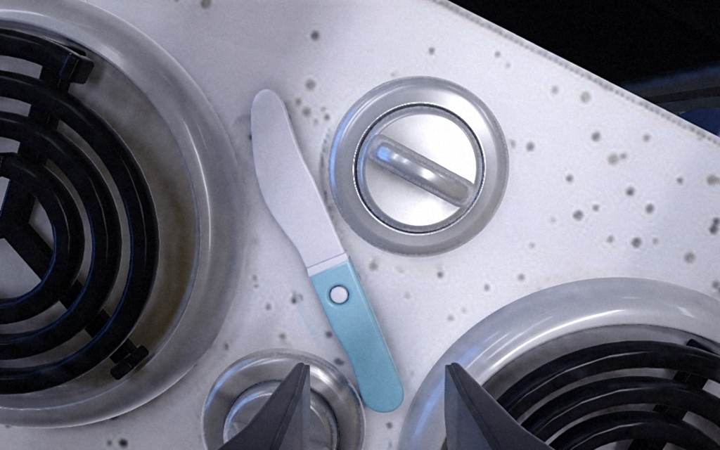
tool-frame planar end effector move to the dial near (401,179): 8mm to the right; 43mm up
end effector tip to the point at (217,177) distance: 80mm
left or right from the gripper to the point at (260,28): Left
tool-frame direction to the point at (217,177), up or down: Up
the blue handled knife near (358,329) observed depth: 163mm
